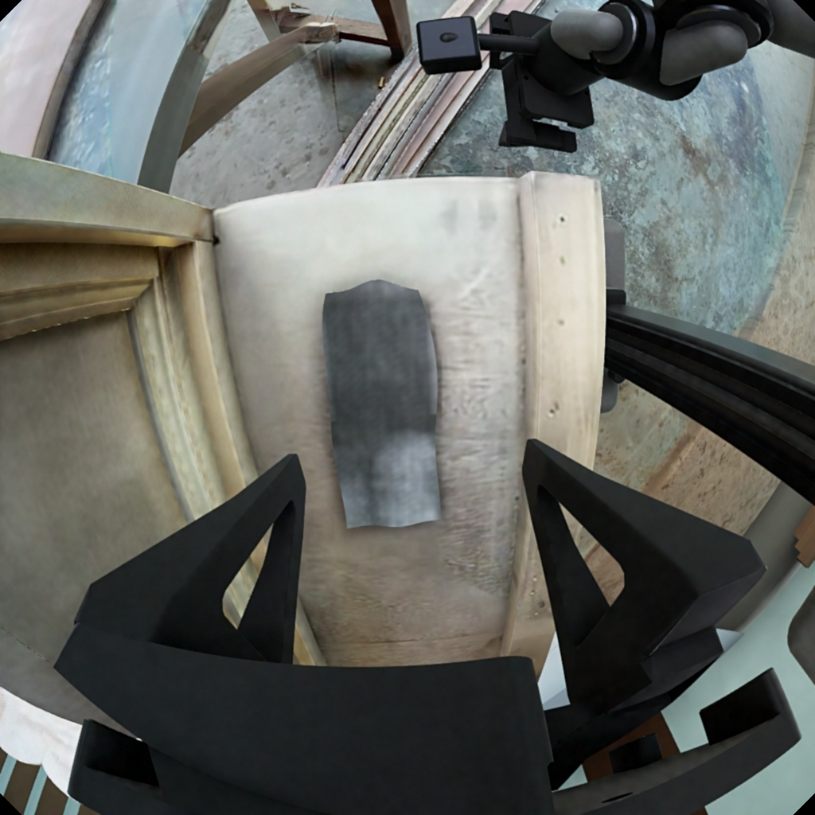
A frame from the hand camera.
Measured from the fingertips, pixel <351, 297> is 71 millimetres away.
Measured against the claw, the grey sandpaper sheet seen at <370, 370> lies left.
Horizontally, pixel <101, 267> is offset from the gripper to the left.
In the pointing direction, the distance still to close between the jaws and the grey sandpaper sheet seen at <370, 370> is 54 millimetres.
The remaining forward travel before the fingers are even with pixel <101, 267> is 8 millimetres.
The left/right gap between the gripper fingers and pixel <796, 365> measures 409 millimetres right.
